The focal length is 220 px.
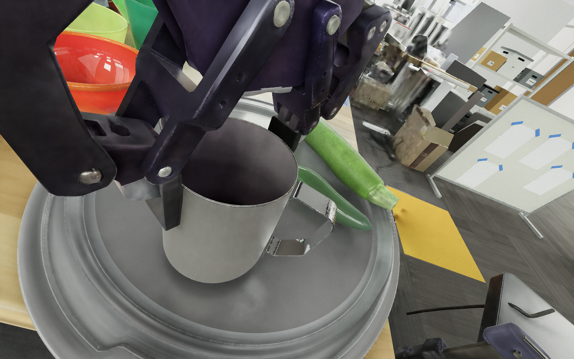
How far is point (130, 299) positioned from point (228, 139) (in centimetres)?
11.6

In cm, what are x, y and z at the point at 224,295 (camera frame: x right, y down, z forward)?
(-4.4, 8.2, 15.3)

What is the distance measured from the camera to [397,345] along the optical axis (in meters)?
0.931

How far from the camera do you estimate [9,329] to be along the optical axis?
23.60 inches

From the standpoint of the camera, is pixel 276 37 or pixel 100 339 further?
pixel 100 339

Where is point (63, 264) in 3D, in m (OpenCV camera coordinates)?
(-0.131, 0.050, 0.128)

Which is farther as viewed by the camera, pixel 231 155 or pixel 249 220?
pixel 231 155

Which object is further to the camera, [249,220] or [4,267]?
[4,267]

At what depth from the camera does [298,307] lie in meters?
0.165

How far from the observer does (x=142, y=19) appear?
10.90 inches

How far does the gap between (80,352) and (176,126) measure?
5.02 inches

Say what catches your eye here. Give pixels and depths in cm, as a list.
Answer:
- metallic jug (253, 183): 17.2 cm
- long green zucchini (350, 170): 26.5 cm

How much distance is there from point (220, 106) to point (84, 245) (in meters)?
0.152

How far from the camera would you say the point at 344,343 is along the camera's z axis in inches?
5.92

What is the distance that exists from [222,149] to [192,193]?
69 millimetres

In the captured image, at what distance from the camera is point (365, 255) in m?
0.222

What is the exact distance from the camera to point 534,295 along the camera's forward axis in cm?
26.8

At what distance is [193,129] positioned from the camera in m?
0.067
